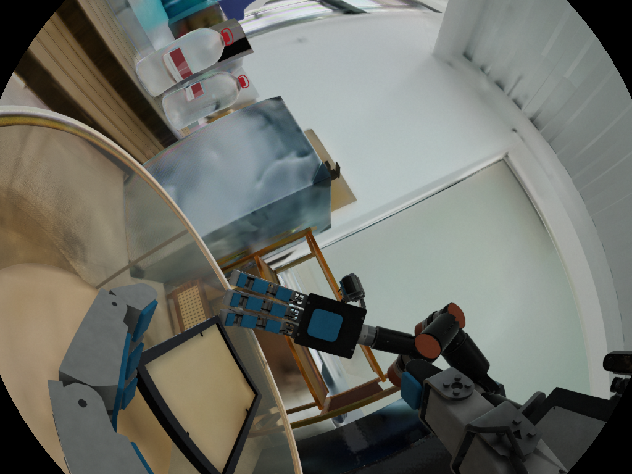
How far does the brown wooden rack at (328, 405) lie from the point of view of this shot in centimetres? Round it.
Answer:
around 74 cm
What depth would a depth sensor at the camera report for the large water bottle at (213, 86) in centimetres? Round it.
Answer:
around 111 cm
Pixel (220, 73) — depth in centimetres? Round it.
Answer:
around 112 cm
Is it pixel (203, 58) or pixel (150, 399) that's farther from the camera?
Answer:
pixel (203, 58)
